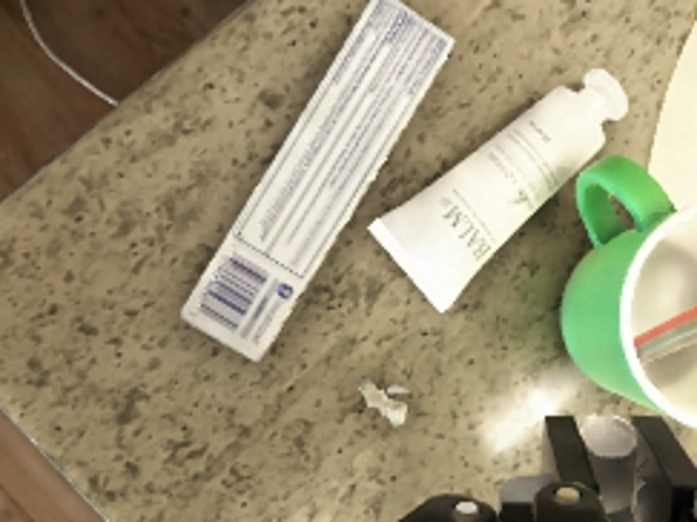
Q: How wide is the long white toothpaste box at <265, 276>, for grasping purposes in millimeters?
A: ~34mm
Q: What depth does the camera see the long white toothpaste box at <265, 276> at in millimeters?
A: ~265mm
Q: How far is it from the white tube at <468, 233> over to the long white toothpaste box at <265, 276> in millimeters?
A: ~80mm
Q: How long is the long white toothpaste box at <265, 276> in actual size in millimeters?
A: ~142mm
